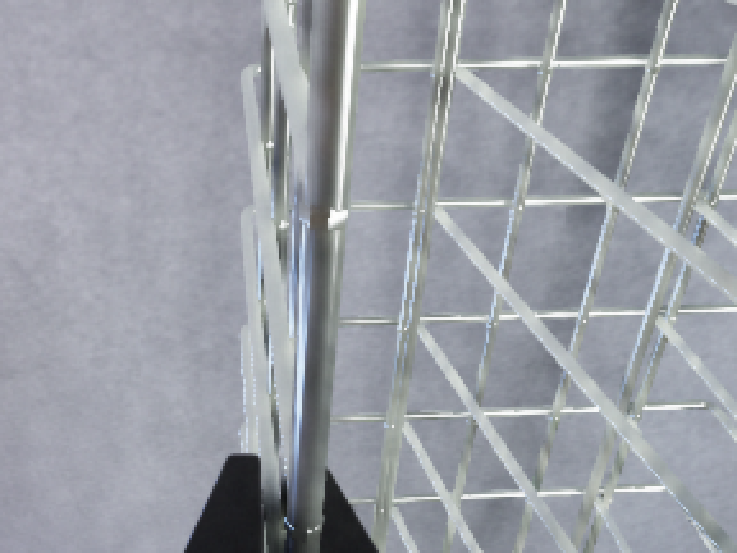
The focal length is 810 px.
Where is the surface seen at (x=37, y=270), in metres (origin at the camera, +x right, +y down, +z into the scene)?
(-0.083, -0.001, 0.194)

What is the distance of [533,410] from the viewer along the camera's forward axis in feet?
0.677

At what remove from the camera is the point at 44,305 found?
20.1 cm

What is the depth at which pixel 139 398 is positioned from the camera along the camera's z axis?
22.2cm

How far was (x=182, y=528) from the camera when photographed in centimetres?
25.6

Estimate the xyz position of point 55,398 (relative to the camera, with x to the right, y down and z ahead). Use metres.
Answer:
(-0.088, 0.034, 0.219)

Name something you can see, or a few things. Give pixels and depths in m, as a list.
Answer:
- silver wire rack [308,344]: 0.055 m

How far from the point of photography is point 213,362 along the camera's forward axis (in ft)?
0.712

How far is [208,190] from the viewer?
18.6cm

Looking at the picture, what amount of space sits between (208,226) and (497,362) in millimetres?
86

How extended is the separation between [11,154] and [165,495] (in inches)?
4.73

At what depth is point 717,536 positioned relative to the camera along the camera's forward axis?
107 mm

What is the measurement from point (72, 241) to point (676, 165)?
0.141 meters

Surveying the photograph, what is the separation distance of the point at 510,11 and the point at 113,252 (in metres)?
0.106

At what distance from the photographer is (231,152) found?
18.1cm
